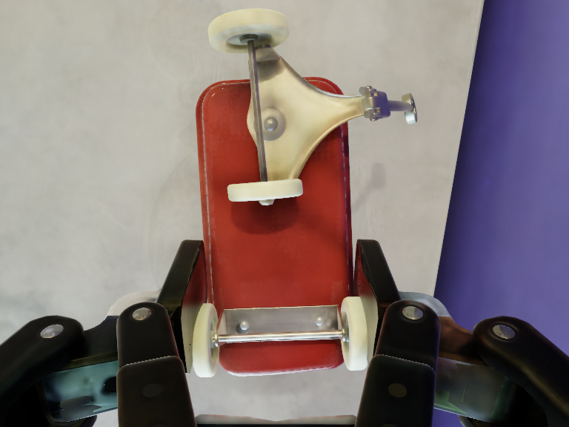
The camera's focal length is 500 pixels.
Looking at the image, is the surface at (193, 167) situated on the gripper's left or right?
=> Left
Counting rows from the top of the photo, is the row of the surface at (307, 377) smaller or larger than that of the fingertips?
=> Larger
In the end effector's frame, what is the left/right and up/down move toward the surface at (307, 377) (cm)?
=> 1.4 cm to the right; 10.1 cm down
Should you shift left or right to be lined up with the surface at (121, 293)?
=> Left
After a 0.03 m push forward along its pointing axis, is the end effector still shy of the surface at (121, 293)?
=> Yes
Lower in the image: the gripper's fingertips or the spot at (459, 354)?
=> The spot at (459, 354)
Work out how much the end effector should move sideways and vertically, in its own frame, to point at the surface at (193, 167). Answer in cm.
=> 3.8 cm to the left; 1.2 cm up
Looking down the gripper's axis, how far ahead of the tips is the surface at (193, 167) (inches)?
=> Around 2.6 in
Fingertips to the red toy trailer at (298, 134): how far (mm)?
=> Around 43 mm
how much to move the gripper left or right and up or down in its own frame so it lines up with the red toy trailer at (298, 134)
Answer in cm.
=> 0.6 cm to the right; 4.2 cm up
